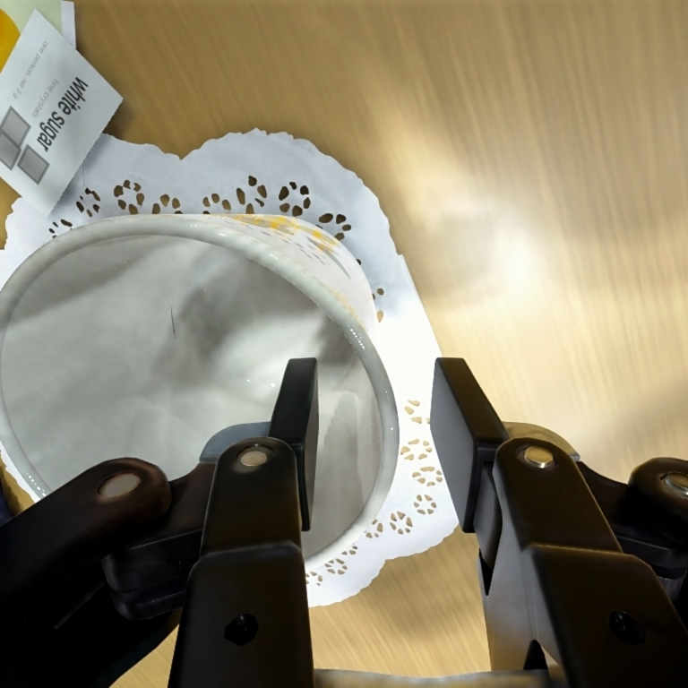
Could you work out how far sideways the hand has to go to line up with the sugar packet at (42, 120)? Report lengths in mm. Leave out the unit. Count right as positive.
-115
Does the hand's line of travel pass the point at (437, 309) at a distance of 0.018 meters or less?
nope
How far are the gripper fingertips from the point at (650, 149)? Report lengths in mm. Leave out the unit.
124
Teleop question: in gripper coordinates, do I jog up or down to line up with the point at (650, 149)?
up
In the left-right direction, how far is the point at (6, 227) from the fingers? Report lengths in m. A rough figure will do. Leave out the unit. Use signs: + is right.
-0.14
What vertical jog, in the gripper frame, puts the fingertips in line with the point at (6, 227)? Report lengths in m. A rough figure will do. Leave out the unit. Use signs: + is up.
0.03
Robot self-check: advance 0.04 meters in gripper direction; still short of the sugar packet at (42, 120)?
yep
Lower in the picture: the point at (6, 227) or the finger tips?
the finger tips
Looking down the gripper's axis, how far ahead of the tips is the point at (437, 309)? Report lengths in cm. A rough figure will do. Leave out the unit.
6
